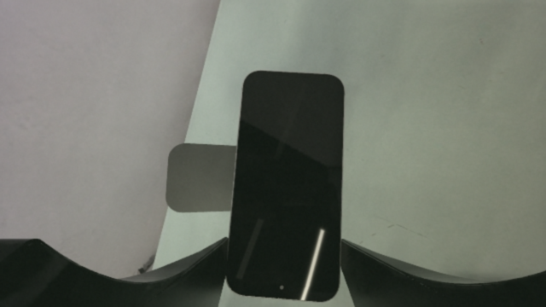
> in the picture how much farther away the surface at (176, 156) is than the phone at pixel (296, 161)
60mm
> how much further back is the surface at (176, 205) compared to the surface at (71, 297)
154mm
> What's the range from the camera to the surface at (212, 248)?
99mm
